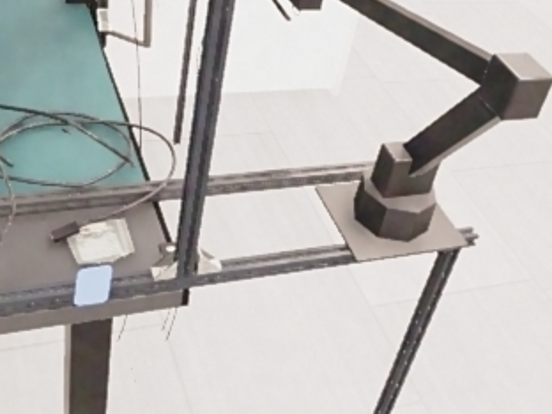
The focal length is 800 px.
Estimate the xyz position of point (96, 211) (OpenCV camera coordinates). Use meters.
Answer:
(-0.219, 0.005, 0.977)

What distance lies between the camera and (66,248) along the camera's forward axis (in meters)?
0.92

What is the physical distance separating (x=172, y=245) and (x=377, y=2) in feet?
1.27

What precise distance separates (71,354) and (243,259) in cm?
24.6

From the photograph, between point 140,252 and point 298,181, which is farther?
point 298,181

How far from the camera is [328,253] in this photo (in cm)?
96.1

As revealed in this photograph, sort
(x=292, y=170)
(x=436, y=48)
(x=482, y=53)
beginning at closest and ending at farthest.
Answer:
(x=482, y=53)
(x=436, y=48)
(x=292, y=170)

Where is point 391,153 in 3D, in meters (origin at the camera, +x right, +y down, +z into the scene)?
(0.139, -0.065, 0.947)

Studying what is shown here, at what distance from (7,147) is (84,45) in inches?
11.21

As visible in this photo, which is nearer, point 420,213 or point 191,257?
point 191,257

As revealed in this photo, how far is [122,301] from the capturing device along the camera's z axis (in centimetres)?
88.2

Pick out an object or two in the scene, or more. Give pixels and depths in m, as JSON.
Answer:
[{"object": "coiled dark grey cable", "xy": [71, 229], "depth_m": 0.928}]

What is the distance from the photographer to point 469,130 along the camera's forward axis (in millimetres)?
830

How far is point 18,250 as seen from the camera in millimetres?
908

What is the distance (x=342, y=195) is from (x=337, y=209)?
0.03m

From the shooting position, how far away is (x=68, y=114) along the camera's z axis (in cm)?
109.3

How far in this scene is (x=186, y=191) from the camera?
811 millimetres

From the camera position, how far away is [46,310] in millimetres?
852
